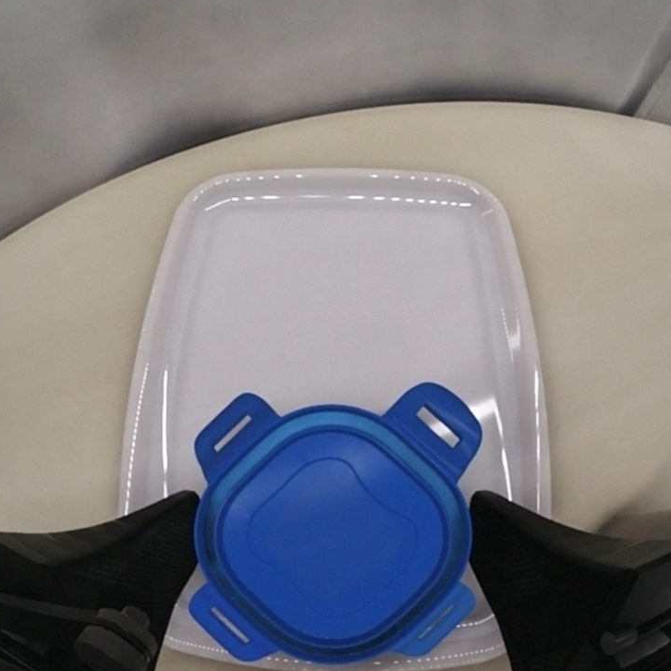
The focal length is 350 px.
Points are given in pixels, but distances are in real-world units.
Going straight from point (178,500) to point (313,353) covers 89 millimeters.
The blue lid at (311,574) appears at a camera distance of 93 millimeters.
Point (407,236) sits 184 millimeters from the camera.
